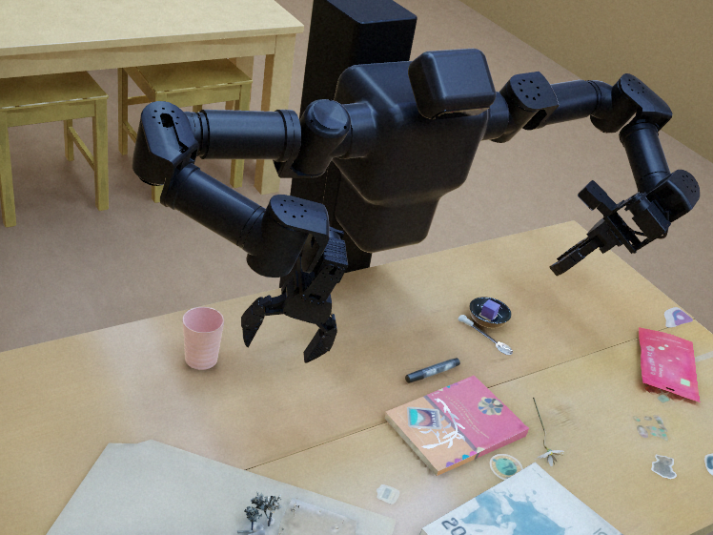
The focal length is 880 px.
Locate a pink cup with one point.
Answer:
(196, 349)

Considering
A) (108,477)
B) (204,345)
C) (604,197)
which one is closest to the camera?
(108,477)

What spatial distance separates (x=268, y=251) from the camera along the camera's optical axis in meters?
1.362

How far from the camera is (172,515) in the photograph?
1428mm

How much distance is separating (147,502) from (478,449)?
1.969ft

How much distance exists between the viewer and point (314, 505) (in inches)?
58.13

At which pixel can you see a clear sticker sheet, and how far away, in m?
(647, 429), 1.762 m

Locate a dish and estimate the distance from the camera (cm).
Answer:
[477, 307], 198.0 cm

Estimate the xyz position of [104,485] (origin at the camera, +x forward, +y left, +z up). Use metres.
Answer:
(1.455, 0.418, -0.362)

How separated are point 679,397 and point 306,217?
38.46 inches

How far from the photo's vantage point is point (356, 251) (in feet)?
6.781

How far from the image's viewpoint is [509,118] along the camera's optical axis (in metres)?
1.789

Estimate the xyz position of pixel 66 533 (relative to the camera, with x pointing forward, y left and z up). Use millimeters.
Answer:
(1372, 454, -416)

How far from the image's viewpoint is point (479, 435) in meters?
1.657

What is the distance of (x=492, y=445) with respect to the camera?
164.0cm

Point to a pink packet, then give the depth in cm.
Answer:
(667, 363), 191.8 cm

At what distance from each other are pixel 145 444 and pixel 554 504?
0.720 metres

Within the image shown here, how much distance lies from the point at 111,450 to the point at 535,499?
2.429 ft

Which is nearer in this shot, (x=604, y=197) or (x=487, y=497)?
(x=487, y=497)

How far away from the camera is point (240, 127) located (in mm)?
1488

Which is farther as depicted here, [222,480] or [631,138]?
[631,138]
